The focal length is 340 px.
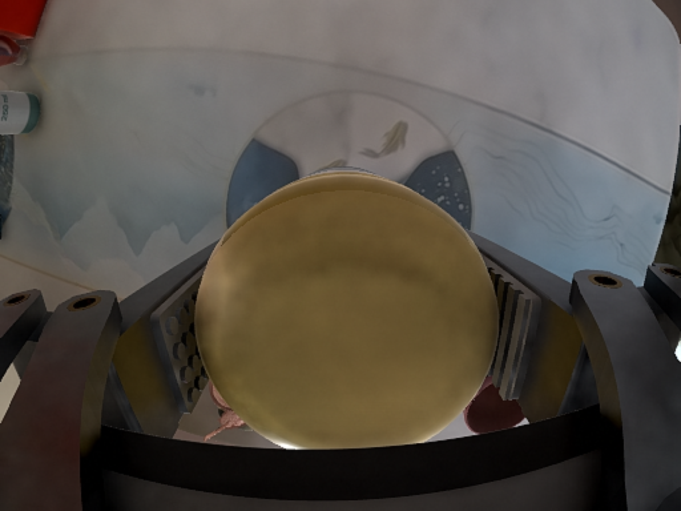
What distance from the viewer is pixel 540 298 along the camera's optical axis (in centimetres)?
4.9

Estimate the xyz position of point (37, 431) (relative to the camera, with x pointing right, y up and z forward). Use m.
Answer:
(-0.023, -0.014, 0.016)

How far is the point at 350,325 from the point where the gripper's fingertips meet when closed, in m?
0.057

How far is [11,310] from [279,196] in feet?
0.170

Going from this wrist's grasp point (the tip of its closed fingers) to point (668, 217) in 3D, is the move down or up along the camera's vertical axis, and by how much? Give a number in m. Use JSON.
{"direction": "up", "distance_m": 0.074}

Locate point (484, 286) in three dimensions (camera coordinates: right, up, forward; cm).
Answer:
(2.4, -0.5, 5.2)

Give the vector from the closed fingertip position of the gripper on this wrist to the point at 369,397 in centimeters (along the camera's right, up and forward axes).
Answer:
(0.4, -2.1, -5.2)

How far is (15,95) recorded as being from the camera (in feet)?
0.734

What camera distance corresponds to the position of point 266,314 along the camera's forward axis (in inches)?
1.97

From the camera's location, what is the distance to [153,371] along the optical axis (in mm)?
48

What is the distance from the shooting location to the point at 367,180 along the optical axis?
5.5 centimetres

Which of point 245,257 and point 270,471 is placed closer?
point 270,471

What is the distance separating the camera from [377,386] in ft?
0.176

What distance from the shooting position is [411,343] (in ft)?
0.169

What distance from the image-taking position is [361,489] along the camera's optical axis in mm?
20

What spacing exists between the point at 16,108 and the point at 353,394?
0.453 m

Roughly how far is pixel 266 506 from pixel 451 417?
4.9 cm

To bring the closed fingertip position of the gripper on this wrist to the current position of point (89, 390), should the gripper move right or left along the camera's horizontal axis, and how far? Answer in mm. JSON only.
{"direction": "left", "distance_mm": 24}

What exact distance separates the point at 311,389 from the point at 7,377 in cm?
108.0

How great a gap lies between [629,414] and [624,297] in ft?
0.083

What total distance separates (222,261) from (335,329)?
2.1cm

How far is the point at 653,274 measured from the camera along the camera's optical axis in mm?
40

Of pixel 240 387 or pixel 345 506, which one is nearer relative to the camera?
pixel 345 506

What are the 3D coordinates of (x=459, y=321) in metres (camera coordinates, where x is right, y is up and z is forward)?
(0.019, -0.010, 0.050)
